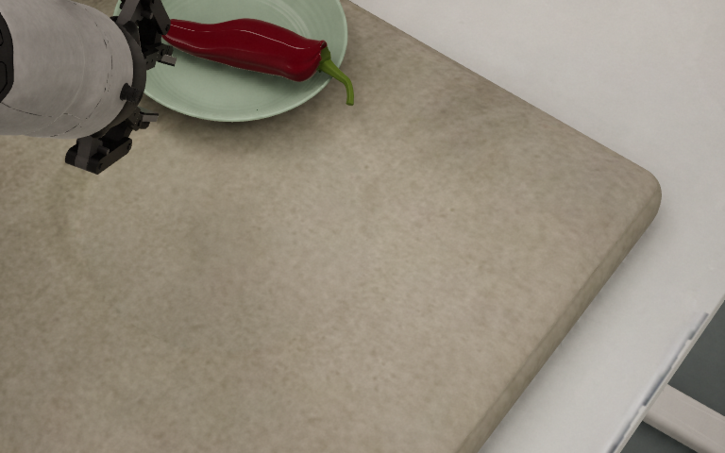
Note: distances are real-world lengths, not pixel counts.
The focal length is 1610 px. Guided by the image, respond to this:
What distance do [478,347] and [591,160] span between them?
208 mm

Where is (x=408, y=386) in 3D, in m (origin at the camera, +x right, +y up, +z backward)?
(0.034, -0.117, -1.177)

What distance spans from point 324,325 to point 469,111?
0.24 meters

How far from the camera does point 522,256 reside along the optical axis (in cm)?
125.1

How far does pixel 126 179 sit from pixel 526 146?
32.5 cm

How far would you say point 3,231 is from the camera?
1.23 metres

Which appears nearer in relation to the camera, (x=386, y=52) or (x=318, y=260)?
(x=318, y=260)

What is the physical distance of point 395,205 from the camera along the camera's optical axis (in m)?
1.27

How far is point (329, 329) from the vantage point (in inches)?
47.26

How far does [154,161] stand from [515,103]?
12.05 inches

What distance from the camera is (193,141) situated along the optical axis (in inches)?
50.98

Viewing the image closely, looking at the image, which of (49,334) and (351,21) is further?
(351,21)

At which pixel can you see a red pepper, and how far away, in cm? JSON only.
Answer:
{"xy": [258, 36], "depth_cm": 130.2}

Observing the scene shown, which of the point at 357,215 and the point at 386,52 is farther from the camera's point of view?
the point at 386,52

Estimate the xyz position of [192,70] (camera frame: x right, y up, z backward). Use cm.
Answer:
(-14.1, 12.9, -133.0)

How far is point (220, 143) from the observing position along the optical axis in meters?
1.29

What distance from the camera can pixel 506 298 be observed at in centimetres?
122.7

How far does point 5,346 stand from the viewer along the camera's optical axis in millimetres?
1174
